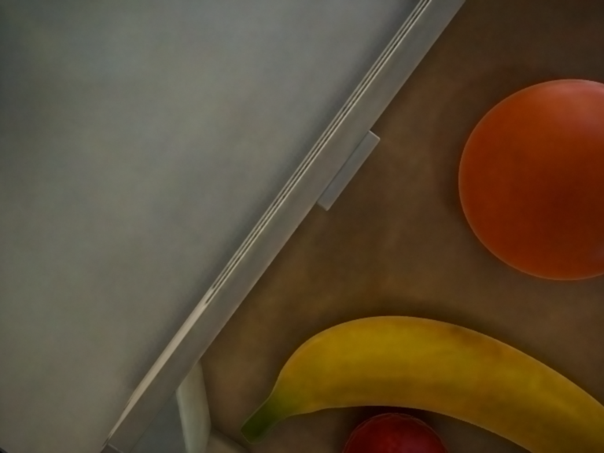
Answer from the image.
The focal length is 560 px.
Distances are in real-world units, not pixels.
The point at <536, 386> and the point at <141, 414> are 6.0 inches apart.
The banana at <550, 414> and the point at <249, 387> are 4.9 inches apart.
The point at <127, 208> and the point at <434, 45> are 5.8 inches apart.
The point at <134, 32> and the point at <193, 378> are 5.7 inches apart.
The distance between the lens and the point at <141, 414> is 7.8 inches.
